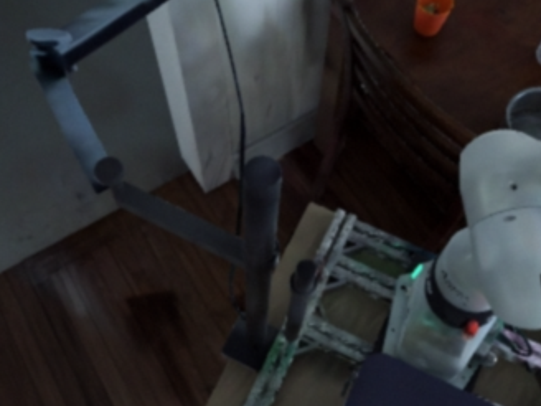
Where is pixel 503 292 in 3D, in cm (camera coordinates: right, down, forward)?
(26.8, 10.3, 73.8)

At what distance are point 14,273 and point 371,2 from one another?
1.343 metres

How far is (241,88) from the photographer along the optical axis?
170.4cm

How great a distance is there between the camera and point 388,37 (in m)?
1.416

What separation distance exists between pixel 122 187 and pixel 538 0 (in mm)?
1148

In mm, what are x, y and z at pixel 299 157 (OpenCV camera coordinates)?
(97, -154, 2157)

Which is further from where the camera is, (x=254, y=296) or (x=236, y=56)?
(x=236, y=56)

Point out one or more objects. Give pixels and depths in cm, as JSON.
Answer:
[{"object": "chair", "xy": [409, 136], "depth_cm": 137.0}]

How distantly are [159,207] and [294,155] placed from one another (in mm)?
1434

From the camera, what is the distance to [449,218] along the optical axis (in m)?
1.497

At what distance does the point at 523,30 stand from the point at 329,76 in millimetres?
545

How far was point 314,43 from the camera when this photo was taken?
5.668 ft

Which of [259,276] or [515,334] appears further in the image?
[515,334]

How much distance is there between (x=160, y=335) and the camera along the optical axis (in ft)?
6.235

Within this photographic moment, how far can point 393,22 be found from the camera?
1.434 meters

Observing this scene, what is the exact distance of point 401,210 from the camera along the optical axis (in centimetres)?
207.6

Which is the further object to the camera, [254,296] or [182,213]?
[254,296]

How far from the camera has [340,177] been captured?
6.974ft
